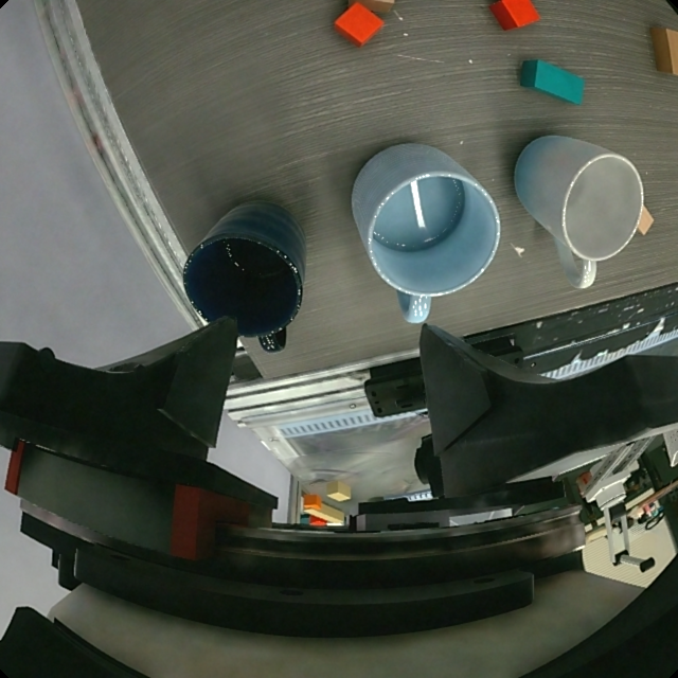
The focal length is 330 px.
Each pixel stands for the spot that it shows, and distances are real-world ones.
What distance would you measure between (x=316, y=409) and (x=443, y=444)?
0.344 m

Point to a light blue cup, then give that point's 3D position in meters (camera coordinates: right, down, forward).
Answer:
[447, 214], at (0.096, -0.110, 0.263)

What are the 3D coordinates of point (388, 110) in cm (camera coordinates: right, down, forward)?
(3.9, -17.9, 21.0)

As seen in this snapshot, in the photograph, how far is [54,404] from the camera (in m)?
0.042

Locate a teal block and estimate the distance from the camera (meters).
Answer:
(564,89), 0.161 meters

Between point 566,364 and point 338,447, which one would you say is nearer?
point 566,364

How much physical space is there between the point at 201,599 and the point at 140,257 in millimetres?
409

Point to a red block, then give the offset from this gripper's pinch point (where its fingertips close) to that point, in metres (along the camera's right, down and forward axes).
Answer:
(509, 20), offset (0.132, -0.228, -0.008)

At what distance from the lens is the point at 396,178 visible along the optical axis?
0.587 ft

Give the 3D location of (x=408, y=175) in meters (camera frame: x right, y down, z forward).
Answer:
(0.041, -0.097, 0.173)

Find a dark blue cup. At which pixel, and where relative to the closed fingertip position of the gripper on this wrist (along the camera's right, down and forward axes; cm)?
[243,254], offset (-8.4, -6.8, 14.4)

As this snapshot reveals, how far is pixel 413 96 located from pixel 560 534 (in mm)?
276

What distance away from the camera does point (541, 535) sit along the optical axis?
2.9cm

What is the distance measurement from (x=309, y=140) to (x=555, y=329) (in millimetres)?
362

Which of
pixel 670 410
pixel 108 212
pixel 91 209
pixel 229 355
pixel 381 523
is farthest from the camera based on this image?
pixel 108 212

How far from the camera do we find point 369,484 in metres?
0.628

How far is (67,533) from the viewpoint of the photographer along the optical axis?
2.7cm

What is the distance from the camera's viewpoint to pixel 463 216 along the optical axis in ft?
0.839

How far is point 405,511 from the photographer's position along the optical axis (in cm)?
7.0

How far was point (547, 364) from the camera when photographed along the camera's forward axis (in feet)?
1.296

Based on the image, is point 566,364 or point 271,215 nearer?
point 271,215
